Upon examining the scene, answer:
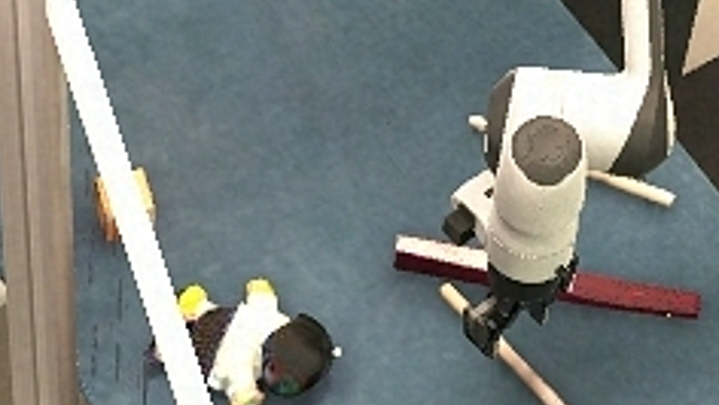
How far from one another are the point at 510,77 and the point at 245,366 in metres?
0.43

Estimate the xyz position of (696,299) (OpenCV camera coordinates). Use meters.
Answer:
(0.359, 0.104, 3.504)

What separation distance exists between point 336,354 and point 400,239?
16.4 centimetres

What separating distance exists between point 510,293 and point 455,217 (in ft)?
0.31

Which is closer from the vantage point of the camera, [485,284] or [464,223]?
[464,223]

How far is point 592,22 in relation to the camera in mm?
3936

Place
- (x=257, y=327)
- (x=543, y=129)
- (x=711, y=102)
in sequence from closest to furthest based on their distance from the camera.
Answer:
(x=543, y=129)
(x=257, y=327)
(x=711, y=102)

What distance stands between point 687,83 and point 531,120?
1.26 m

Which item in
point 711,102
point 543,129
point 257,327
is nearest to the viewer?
point 543,129

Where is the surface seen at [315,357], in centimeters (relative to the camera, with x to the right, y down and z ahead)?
(-4.6, 16.0, 339.2)

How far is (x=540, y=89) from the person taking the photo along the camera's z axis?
3.20 metres

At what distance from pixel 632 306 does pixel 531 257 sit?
1.011 ft

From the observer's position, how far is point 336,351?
340.2cm

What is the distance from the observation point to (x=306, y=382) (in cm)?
339.0

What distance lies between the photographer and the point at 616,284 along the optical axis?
3508mm

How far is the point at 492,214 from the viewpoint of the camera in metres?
3.23

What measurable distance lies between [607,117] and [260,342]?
463mm

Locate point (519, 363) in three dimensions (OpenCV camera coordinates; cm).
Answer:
(16.7, 16.9, 344.2)

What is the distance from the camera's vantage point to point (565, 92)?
3208 mm

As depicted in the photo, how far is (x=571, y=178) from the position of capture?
313.2 centimetres

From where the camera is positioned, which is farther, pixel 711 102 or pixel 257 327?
pixel 711 102

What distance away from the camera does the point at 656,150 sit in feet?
10.54
